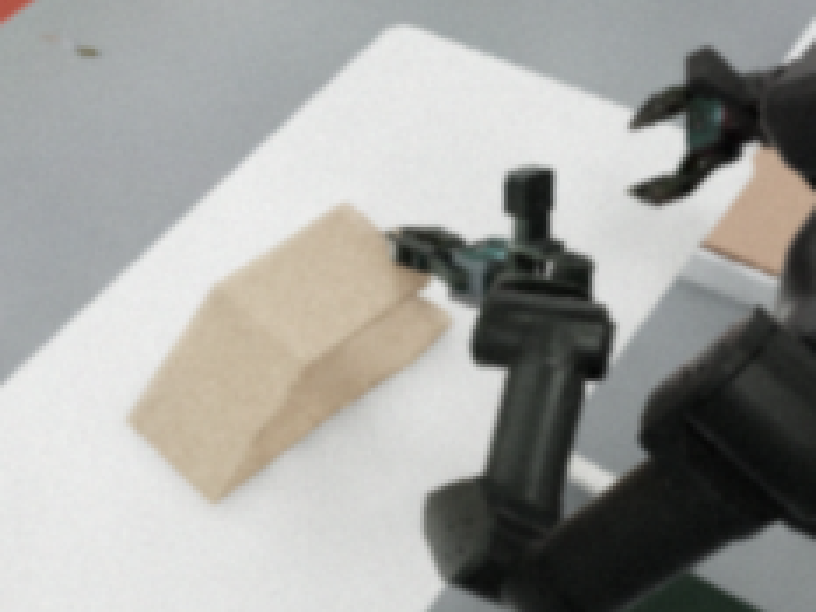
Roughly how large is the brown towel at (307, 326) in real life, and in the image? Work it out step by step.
Physical size ≈ 35.5 cm
Opposite edges: (147, 442), (395, 264)
Size in the image = √((395 − 147)² + (442 − 264)²) = 305 px
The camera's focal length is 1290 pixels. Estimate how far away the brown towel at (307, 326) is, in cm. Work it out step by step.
Depth = focal length × physical size ÷ size in the image = 1290 × 35.5 ÷ 305 = 150.1 cm
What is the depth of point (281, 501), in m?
1.479
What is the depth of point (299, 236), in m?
1.517
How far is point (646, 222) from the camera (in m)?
1.722
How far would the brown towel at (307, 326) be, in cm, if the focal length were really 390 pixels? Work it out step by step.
Depth = focal length × physical size ÷ size in the image = 390 × 35.5 ÷ 305 = 45.4 cm
